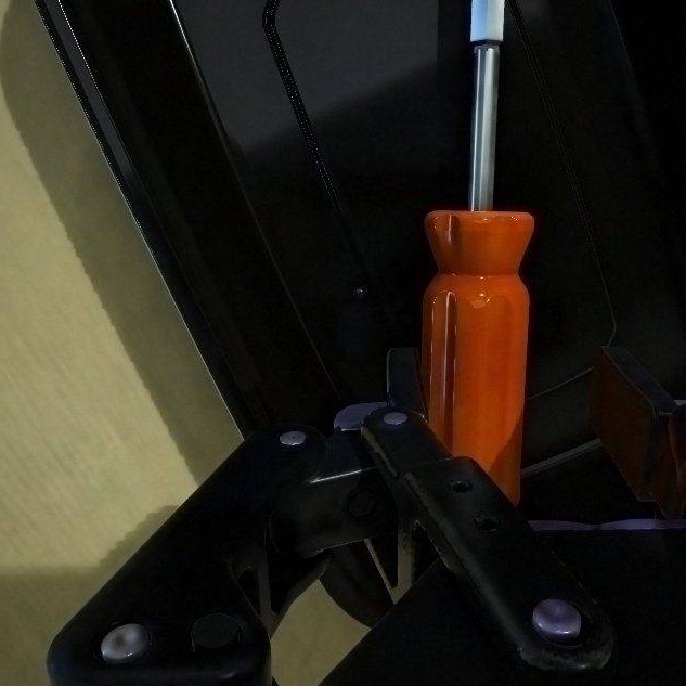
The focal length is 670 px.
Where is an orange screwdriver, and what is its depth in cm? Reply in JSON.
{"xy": [477, 339], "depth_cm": 17.3}
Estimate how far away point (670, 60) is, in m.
0.17
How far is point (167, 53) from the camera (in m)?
0.17
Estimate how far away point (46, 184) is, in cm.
18.8
